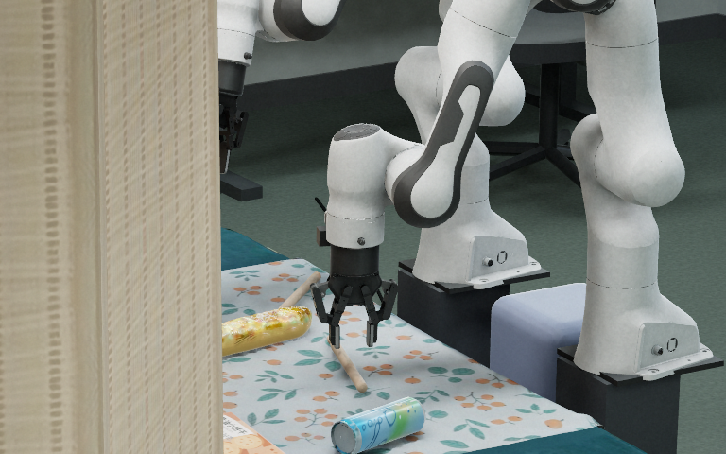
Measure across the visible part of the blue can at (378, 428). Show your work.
Actual size ≈ 5.3 cm
Opposite edges: (372, 408), (384, 443)
Apparent size = √((384 - 372)² + (443 - 408)²) = 37 px
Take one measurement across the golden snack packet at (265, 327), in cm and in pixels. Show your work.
Actual size ≈ 5.5 cm
Opposite edges: (262, 313), (269, 345)
Apparent size = √((269 - 262)² + (345 - 313)²) = 33 px
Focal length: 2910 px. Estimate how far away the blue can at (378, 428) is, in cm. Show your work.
Depth = focal length · actual size / apparent size = 2910 · 5.3 / 37 = 416.8 cm
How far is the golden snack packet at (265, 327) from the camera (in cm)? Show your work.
Depth = focal length · actual size / apparent size = 2910 · 5.5 / 33 = 485.0 cm
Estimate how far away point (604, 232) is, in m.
4.496
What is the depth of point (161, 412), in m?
3.447
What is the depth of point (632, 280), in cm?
450.2
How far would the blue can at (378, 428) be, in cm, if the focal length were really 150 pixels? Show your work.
Depth = focal length · actual size / apparent size = 150 · 5.3 / 37 = 21.5 cm
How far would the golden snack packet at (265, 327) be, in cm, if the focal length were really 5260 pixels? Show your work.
Depth = focal length · actual size / apparent size = 5260 · 5.5 / 33 = 876.7 cm
